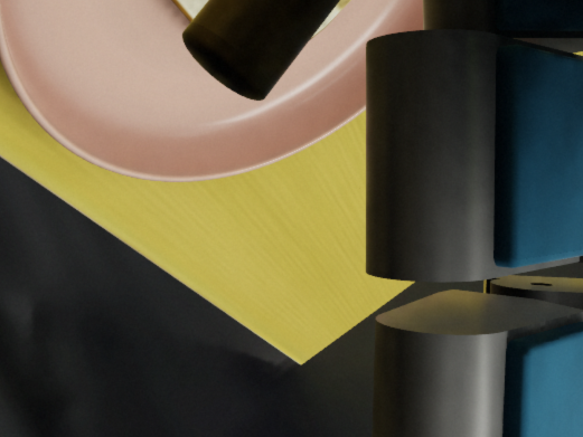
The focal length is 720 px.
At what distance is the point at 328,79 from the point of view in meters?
0.354

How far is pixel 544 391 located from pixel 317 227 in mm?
414

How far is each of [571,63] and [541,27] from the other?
0.029 meters

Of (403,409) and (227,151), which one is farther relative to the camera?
(227,151)

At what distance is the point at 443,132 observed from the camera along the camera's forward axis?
68 mm

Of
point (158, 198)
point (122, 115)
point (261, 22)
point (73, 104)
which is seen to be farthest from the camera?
point (158, 198)

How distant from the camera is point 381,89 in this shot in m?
0.071

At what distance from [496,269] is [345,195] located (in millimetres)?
402

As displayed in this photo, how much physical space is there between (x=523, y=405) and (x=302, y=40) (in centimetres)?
5.5

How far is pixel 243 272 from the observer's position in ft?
1.565

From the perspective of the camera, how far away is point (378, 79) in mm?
71

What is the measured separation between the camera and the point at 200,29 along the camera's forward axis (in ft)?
0.307

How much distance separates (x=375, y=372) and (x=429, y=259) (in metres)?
0.014

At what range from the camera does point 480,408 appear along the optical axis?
0.225 ft

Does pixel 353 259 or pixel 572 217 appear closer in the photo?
pixel 572 217

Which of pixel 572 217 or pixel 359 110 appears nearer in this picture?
pixel 572 217

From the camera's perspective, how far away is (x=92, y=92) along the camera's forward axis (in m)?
0.287

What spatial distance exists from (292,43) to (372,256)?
3.6cm

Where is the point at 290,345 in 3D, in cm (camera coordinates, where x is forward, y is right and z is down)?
(61.9, -0.1, 11.0)

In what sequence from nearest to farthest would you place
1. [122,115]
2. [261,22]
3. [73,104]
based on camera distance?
1. [261,22]
2. [73,104]
3. [122,115]

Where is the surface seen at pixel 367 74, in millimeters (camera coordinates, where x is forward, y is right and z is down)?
(74, 8, -15)

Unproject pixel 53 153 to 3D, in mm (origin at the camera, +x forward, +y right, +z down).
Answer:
(310, -102, -28)

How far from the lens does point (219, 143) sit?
1.107 feet
